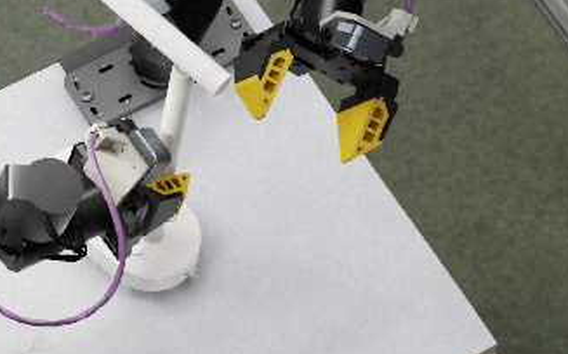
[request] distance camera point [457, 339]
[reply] ~2.95m.
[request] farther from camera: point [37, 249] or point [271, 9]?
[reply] Point [271, 9].
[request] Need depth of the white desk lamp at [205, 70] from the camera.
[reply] ~2.63m.
